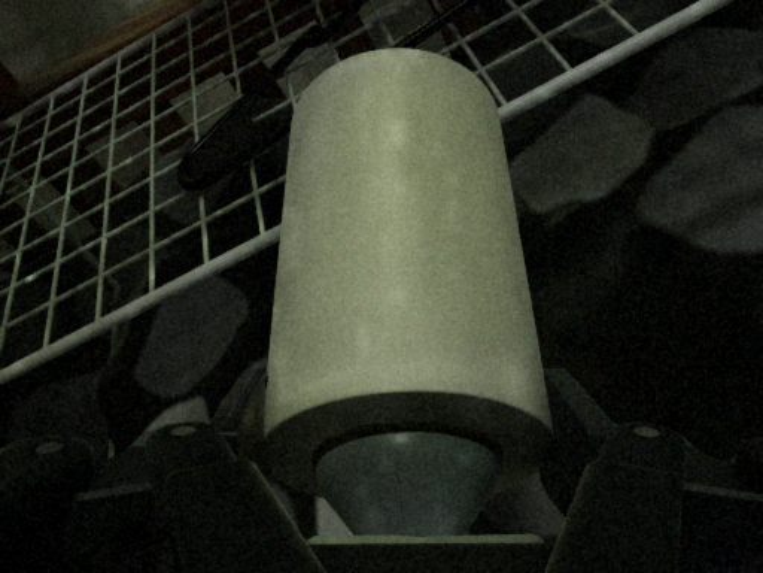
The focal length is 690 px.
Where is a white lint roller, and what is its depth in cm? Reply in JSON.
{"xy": [374, 361], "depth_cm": 12.4}
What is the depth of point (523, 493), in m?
0.33
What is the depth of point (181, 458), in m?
0.10
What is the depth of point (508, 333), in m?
0.14
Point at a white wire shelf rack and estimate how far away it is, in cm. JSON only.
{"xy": [114, 318], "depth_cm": 28.5}
